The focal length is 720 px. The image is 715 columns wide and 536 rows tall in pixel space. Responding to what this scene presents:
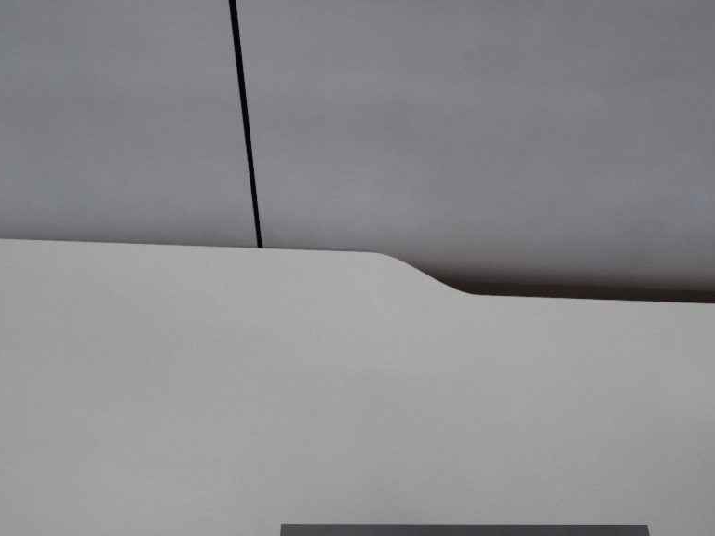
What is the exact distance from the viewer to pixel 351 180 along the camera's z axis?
14.54 inches

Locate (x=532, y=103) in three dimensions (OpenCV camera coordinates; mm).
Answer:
(76, -71, 316)

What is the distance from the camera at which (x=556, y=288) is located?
1.542 ft

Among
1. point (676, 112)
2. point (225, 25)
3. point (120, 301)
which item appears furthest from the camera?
point (120, 301)

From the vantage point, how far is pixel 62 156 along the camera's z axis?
349 mm

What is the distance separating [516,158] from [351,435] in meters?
0.16

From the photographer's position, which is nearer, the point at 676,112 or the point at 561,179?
the point at 676,112

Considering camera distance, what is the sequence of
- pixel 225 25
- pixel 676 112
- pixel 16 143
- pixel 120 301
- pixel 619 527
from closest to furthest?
1. pixel 619 527
2. pixel 225 25
3. pixel 676 112
4. pixel 16 143
5. pixel 120 301

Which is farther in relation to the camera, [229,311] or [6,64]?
[229,311]

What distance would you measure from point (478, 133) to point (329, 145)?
70 mm

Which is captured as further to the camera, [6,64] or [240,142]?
[240,142]

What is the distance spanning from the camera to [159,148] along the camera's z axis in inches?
13.61

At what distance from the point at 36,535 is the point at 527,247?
300 mm

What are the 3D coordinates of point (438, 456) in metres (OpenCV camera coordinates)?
(0.041, 0.095, 0.366)

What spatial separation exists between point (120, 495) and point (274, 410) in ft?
0.28

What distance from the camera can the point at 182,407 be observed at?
370mm

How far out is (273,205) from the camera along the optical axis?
392mm

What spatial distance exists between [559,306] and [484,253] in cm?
5.4

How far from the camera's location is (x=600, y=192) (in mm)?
373

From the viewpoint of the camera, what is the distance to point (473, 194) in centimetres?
37.7

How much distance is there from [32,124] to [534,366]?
281 mm

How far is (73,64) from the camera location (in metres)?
0.29

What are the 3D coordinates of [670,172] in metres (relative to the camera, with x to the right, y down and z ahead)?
(0.153, -0.047, 0.357)
